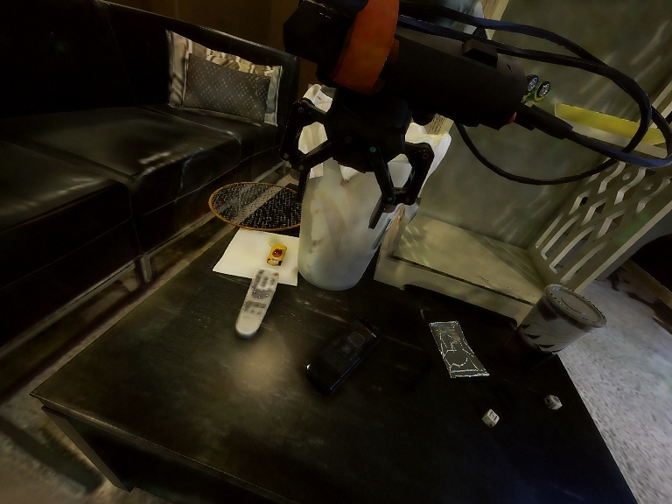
distance camera the black remote at (334,355)
Answer: 41.4 cm.
So how far away from us is the spot at pixel (347,386) in this picture?
Answer: 40.3 cm.
Distance between the spot at pixel (573,177) and the plastic cup at (534,342) please
Answer: 37.8 cm.
